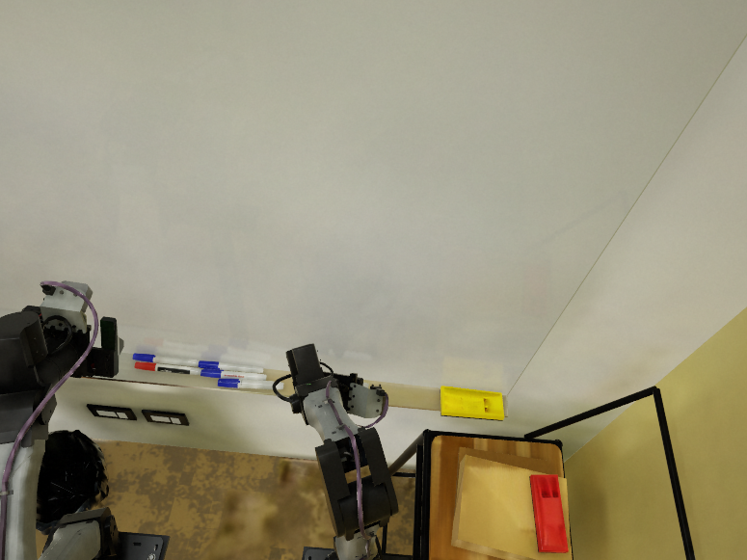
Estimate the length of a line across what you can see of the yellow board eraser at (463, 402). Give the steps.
Physical size ≈ 14.3 cm
Edges: (440, 400), (502, 406)
Size in pixels = √((502 − 440)² + (406 − 400)²) = 62 px
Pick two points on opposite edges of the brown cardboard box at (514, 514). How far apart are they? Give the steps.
Physical size ≈ 21.5 cm
Edges: (507, 559), (523, 457)
Size in pixels = √((523 − 507)² + (559 − 457)²) = 103 px
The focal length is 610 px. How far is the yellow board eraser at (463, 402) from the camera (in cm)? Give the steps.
Distance from the camera = focal length × physical size ÷ size in pixels = 610 × 14.3 ÷ 62 = 140.7 cm
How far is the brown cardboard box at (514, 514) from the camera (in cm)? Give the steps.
Distance from the camera = focal length × physical size ÷ size in pixels = 610 × 21.5 ÷ 103 = 127.3 cm
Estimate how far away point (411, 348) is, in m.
1.260
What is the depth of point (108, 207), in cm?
92.8
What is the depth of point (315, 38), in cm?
66.3
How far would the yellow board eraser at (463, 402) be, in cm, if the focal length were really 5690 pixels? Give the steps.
Distance from the camera = focal length × physical size ÷ size in pixels = 5690 × 14.3 ÷ 62 = 1312.4 cm
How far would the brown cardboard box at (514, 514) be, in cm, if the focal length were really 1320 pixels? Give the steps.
Distance from the camera = focal length × physical size ÷ size in pixels = 1320 × 21.5 ÷ 103 = 275.5 cm
